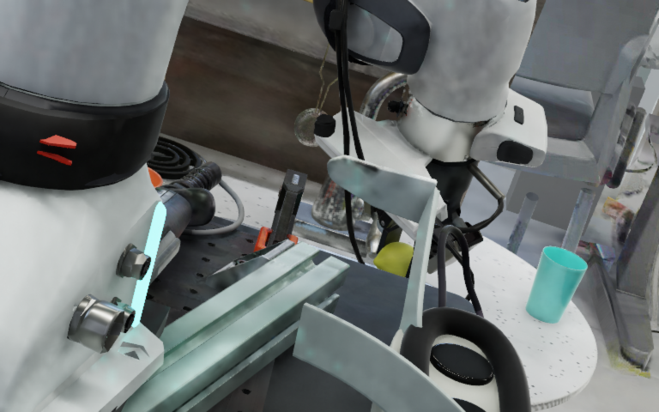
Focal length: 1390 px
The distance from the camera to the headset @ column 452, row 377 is 0.80 m.
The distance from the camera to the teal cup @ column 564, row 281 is 1.39 m.
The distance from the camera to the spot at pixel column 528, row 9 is 1.08 m.
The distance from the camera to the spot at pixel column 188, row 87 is 1.54 m.
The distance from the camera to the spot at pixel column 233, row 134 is 1.55 m.
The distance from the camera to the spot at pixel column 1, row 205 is 0.60 m.
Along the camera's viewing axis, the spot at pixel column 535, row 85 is 2.31 m out.
